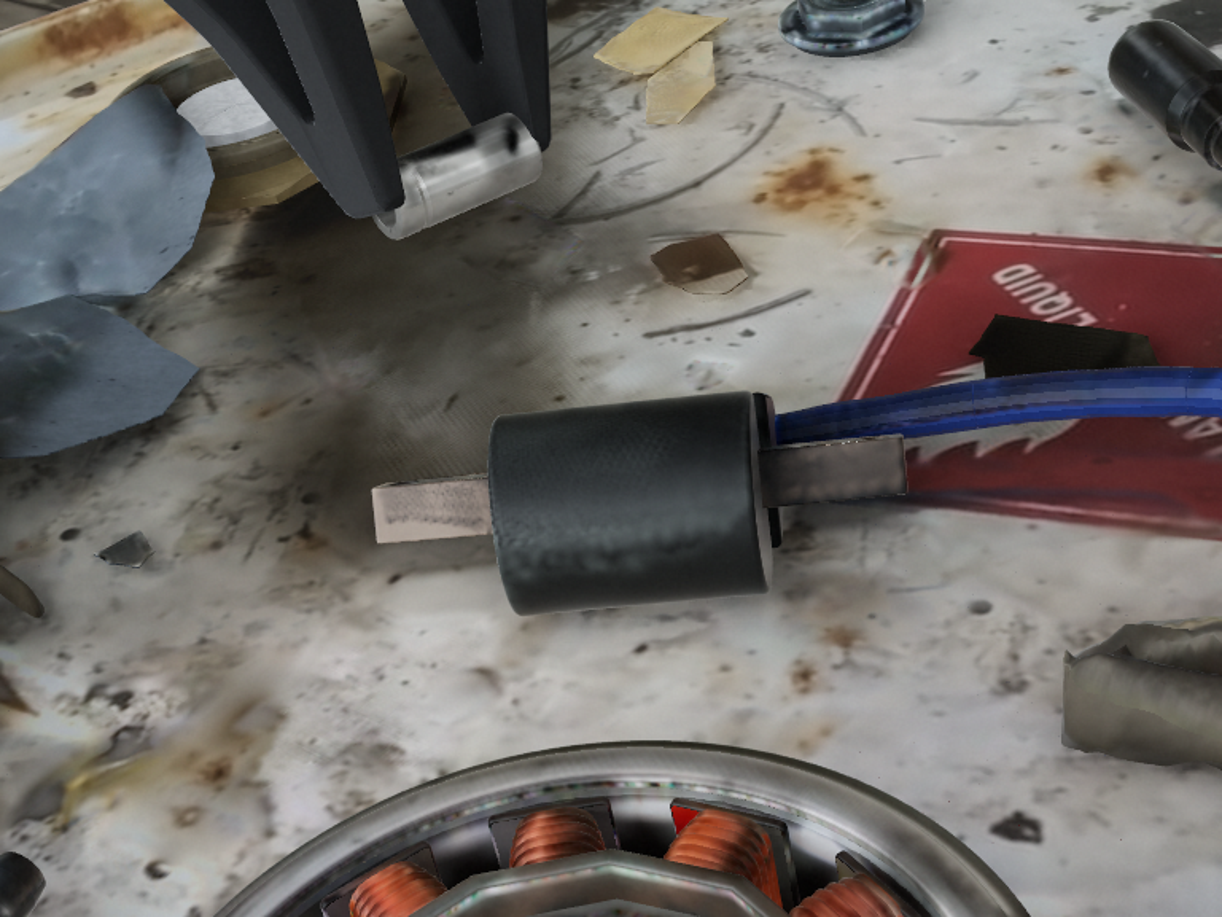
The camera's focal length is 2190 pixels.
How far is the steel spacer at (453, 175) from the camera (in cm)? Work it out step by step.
True size ≈ 1.1 cm
Opposite edges: (438, 140), (468, 209)
Apparent size = sqrt((468 - 438)^2 + (209 - 140)^2) = 75 px
Depth = focal length * true size / apparent size = 2190 * 1.1 / 75 = 32.1 cm
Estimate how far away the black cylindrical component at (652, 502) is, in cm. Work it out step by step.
True size ≈ 9.2 cm
Opposite edges: (375, 530), (906, 477)
Apparent size = sqrt((906 - 375)^2 + (530 - 477)^2) = 534 px
Depth = focal length * true size / apparent size = 2190 * 9.2 / 534 = 37.7 cm
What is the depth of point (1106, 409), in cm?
37.4
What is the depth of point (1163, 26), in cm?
48.3
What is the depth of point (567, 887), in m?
0.269
